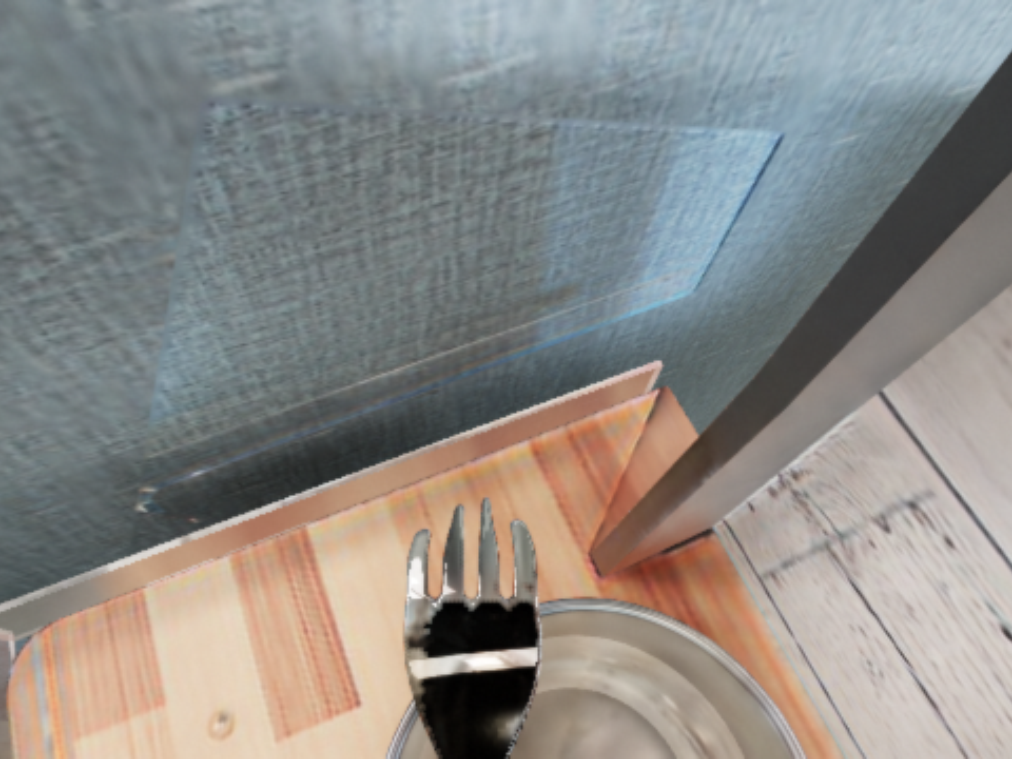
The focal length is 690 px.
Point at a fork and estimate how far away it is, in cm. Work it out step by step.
Pixel: (477, 671)
Endpoints: (402, 628), (541, 628)
Size in pixels = 541 − 402 = 139 px
Physical size ≈ 2.7 cm
Distance from the camera = focal length × physical size ÷ size in pixels = 690 × 2.7 ÷ 139 = 13.4 cm
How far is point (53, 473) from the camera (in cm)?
28.4
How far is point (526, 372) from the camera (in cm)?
38.4
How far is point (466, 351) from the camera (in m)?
0.336
